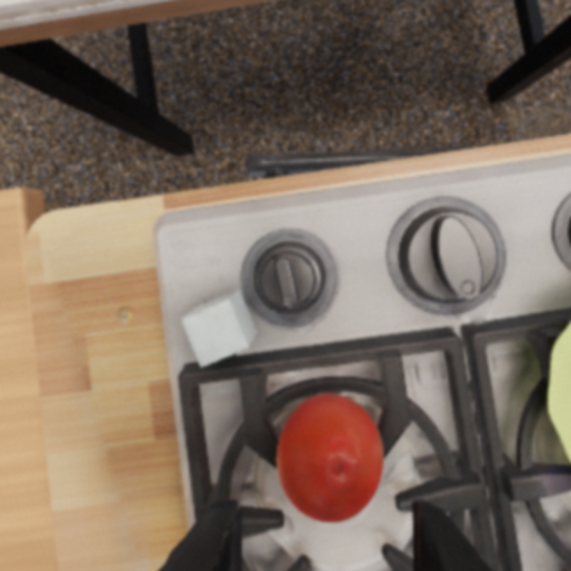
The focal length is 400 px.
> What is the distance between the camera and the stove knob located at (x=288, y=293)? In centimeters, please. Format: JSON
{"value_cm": 18.5}
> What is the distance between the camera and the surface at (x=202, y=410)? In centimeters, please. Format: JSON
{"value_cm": 22.1}
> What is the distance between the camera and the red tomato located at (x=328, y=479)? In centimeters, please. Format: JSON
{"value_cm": 16.7}
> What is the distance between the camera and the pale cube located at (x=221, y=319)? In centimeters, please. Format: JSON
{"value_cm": 18.7}
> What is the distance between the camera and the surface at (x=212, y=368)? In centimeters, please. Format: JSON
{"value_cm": 20.7}
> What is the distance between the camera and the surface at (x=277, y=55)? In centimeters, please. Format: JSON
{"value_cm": 68.7}
